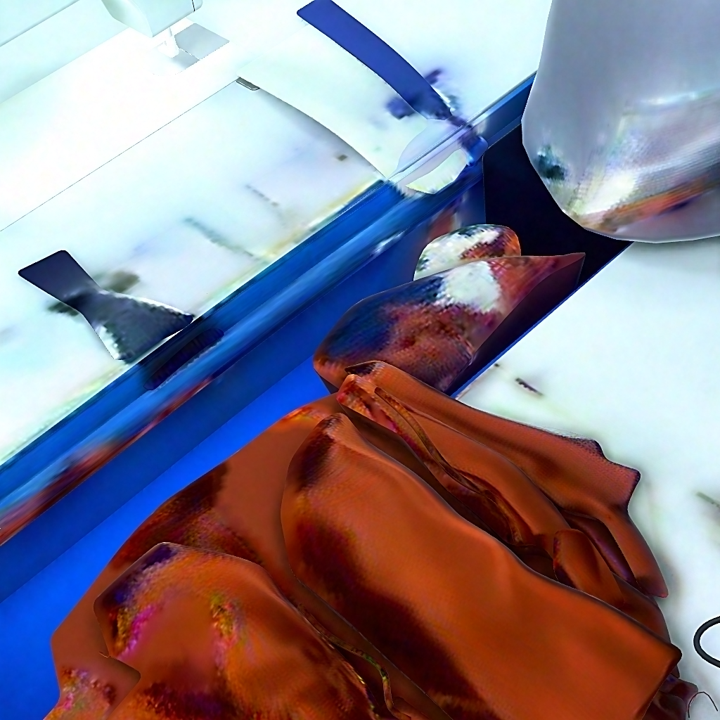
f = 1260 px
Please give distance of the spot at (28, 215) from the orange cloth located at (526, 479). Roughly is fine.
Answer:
The distance is about 59 cm.
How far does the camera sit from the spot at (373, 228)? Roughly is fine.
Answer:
Maybe 119 cm.
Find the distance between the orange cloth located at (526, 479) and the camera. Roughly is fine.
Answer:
Maybe 89 cm.
